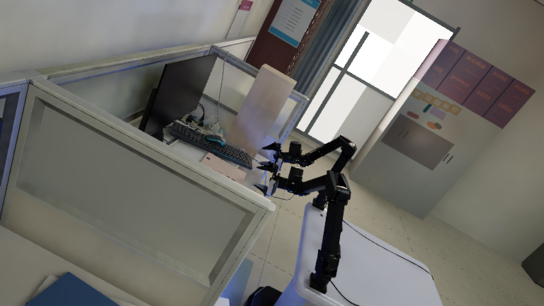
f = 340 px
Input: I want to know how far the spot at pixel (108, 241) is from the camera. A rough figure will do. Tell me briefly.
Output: The depth is 3 ft.
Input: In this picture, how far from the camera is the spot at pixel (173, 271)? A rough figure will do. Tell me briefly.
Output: The depth is 3 ft.
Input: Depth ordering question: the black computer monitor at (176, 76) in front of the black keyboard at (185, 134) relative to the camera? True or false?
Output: true
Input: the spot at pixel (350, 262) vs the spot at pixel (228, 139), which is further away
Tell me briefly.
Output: The spot at pixel (228, 139).
